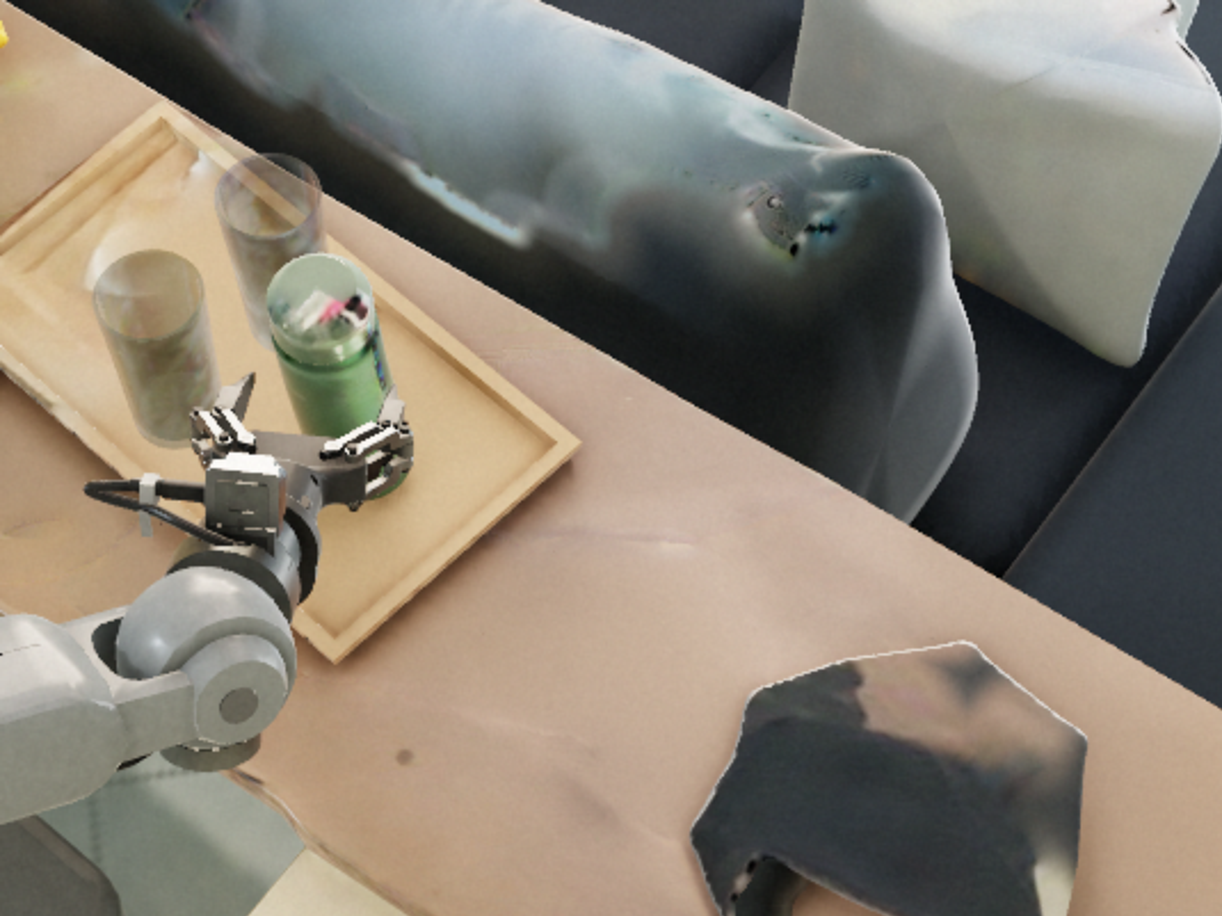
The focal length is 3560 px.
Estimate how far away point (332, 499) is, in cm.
208.8
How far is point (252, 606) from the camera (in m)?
1.906
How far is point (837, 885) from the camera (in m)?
2.185
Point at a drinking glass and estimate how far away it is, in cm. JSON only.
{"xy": [149, 332], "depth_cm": 235.6}
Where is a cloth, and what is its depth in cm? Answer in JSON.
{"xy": [857, 805], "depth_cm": 220.9}
